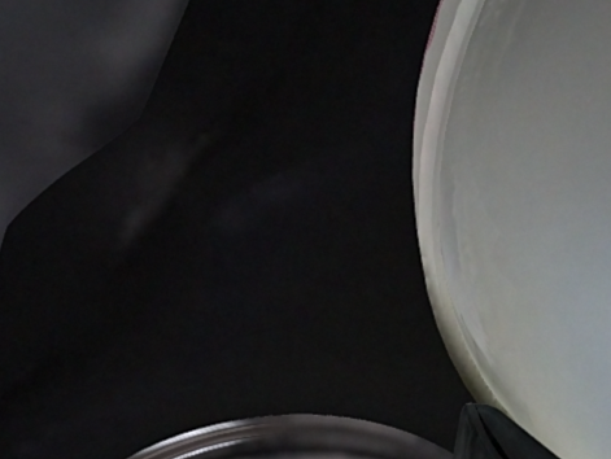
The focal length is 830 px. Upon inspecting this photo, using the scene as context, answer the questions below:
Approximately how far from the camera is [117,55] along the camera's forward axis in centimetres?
13.9

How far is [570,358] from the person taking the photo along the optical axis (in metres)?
0.184

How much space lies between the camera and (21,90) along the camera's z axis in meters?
0.137

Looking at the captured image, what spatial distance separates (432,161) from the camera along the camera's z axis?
12.4cm

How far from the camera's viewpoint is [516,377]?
16.5 cm

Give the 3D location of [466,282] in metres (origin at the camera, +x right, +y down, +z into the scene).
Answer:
(0.031, 0.010, 0.165)

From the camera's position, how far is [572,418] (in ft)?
0.560

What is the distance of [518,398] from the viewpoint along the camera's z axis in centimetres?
15.9

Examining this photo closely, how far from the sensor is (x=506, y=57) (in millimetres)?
176

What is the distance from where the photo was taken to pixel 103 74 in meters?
0.139
